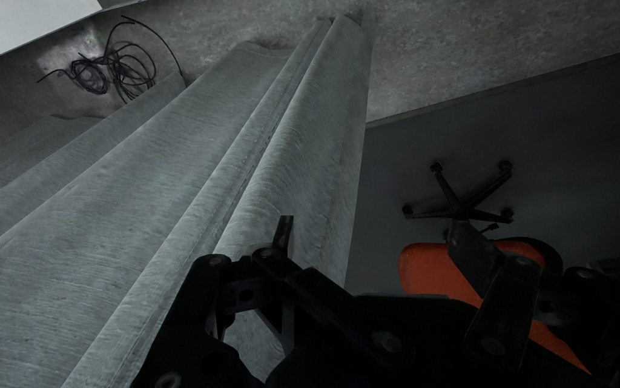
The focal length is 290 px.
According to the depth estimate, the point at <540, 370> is 7 centimetres from the camera.
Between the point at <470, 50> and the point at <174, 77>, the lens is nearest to the point at <470, 50>.
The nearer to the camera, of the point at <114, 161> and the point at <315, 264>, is the point at <315, 264>.
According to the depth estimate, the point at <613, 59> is 111 centimetres from the camera.
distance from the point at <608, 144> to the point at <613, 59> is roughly 42 centimetres
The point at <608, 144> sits 132 centimetres from the camera.
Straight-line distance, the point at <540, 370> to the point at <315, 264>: 30 centimetres.
